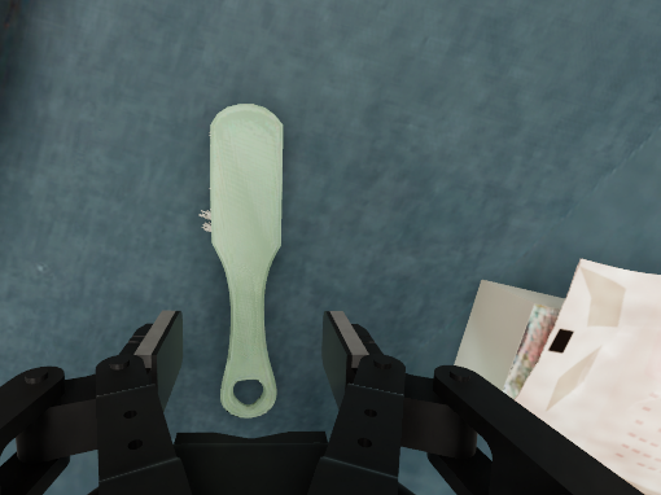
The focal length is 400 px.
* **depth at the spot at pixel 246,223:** 19 centimeters
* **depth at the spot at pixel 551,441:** 9 centimeters
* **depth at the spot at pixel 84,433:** 9 centimeters
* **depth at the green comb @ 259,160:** 18 centimeters
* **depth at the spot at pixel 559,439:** 9 centimeters
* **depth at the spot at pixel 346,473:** 6 centimeters
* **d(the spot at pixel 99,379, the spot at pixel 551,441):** 10 centimeters
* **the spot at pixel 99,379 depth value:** 9 centimeters
